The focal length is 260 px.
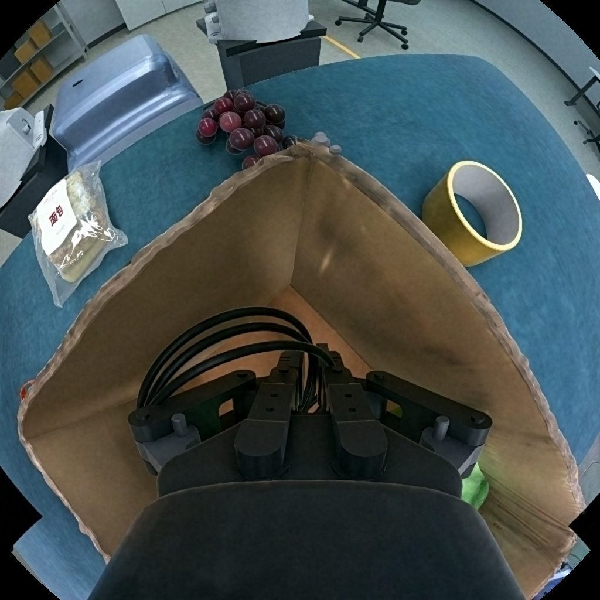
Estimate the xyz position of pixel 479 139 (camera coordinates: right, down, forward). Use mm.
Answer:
(236, -212, 247)

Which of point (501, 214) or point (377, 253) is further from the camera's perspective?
point (501, 214)

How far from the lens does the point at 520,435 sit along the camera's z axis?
63 mm

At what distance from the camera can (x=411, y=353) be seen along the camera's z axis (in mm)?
104

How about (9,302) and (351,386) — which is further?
(9,302)

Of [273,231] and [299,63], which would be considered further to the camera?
[299,63]

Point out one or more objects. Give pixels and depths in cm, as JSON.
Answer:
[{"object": "black coiled cable", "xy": [303, 338], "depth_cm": 12.7}, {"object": "dark red grapes", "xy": [237, 105], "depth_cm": 18.1}, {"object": "bread bag", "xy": [81, 229], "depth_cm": 16.2}]

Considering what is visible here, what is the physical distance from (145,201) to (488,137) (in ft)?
1.414

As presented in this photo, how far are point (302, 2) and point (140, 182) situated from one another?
1.217 ft

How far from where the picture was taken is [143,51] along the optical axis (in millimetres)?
234

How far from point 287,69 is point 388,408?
19.60 inches

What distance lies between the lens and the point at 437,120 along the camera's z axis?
247 mm

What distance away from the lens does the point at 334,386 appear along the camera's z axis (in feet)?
0.302

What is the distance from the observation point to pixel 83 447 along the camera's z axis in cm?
6.7

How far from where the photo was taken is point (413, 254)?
61 millimetres

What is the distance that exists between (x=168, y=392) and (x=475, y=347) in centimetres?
10.0

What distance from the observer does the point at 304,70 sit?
0.838 ft

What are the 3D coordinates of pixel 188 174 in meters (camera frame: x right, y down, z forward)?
(-0.110, -0.124, 0.226)
